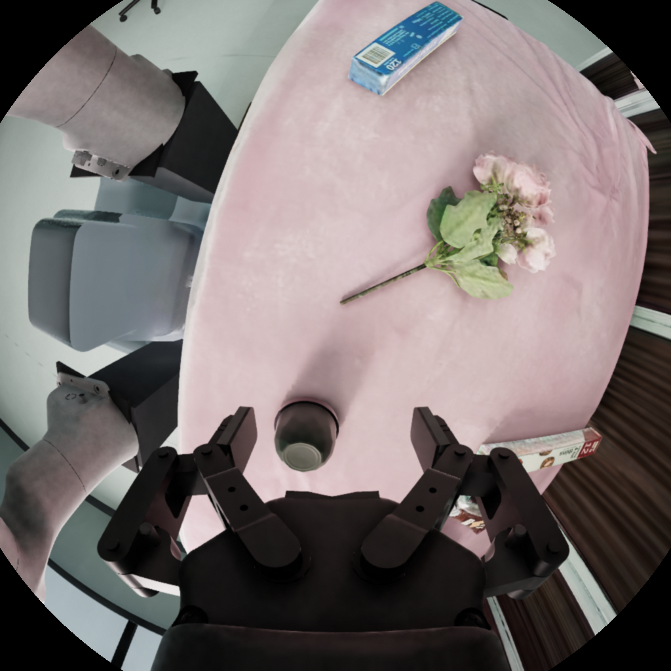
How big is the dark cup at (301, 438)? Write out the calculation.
Real size ≈ 7.2 cm
Edges: (273, 438), (336, 438)
Apparent size = 336 - 273 = 63 px
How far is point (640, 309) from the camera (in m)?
0.295
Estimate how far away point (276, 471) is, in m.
0.371
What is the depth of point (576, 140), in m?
0.237
